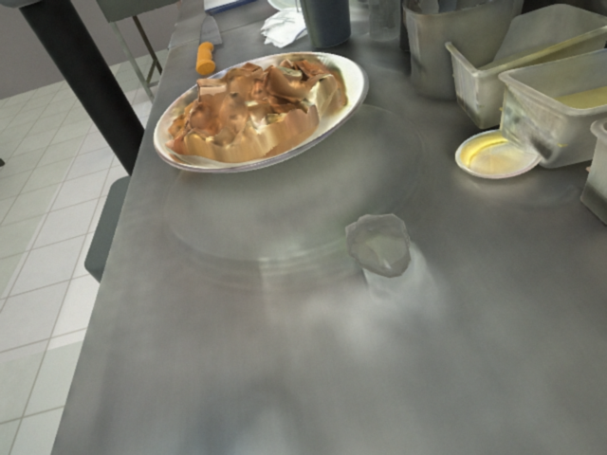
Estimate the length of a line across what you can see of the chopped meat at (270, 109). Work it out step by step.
Actual size ≈ 20.3 cm
Endpoints: (169, 126), (330, 100)
Size in the image = √((330 − 169)² + (126 − 100)²) = 163 px
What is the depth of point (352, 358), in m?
0.261
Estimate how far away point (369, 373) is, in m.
0.252
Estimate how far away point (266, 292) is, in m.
0.318
